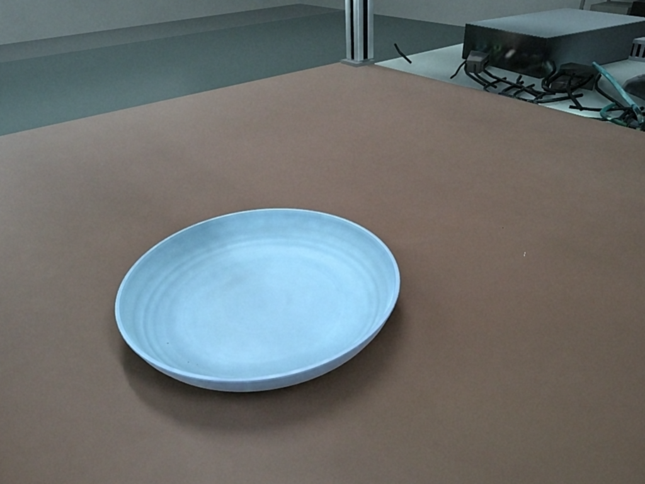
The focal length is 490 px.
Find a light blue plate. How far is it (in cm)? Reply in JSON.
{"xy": [265, 318], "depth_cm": 35.4}
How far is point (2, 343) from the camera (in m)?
0.348
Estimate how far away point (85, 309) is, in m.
0.376
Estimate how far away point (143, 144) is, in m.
0.670
